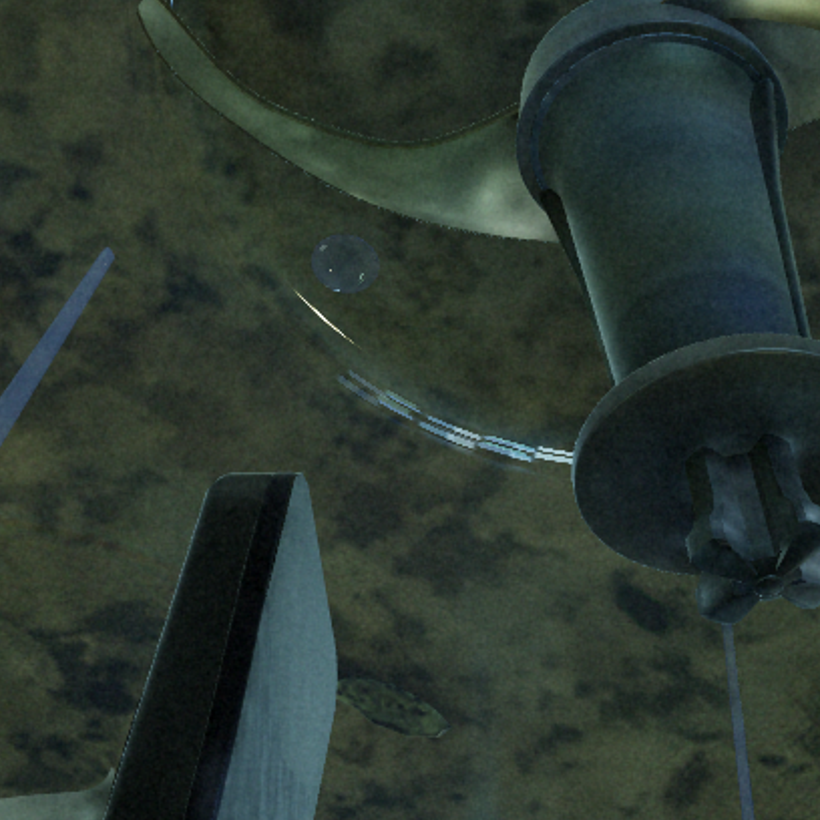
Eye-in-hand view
the spot at pixel (766, 244) in-plane gripper correction - 0.014 m right; 0.009 m up.
the spot at pixel (668, 551) lateral displacement from the jaws - 0.005 m right.
range to the spot at pixel (668, 551) - 0.130 m.
fingers to the spot at pixel (766, 244) forward along the tool axis - 0.033 m.
